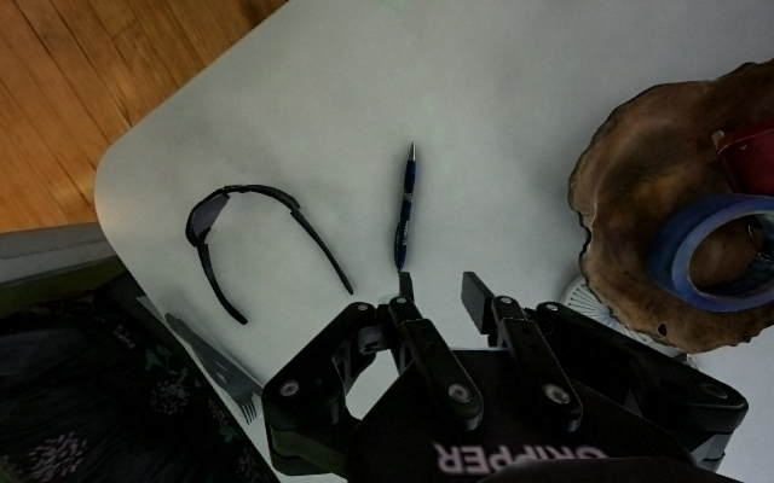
so is the blue tape roll at (745,291) left of the tool tip or what

no

Along the gripper's pointing direction, would the black sunglasses at (200,227) lie beyond a 5 cm advance?

yes

What lateral and vertical jog brings the TCP onto the line toward the black sunglasses at (200,227)?

left by 25.1 cm; up by 0.8 cm

gripper axis vs the blue pen at (398,250): inside 1 cm?

no

How much should the claw move across and up or down to aim at the point at (310,93)?

left by 11.4 cm; up by 15.0 cm

If I wanted my jaws lined up with the point at (264,39), how far would I slide sideways?

left by 15.9 cm

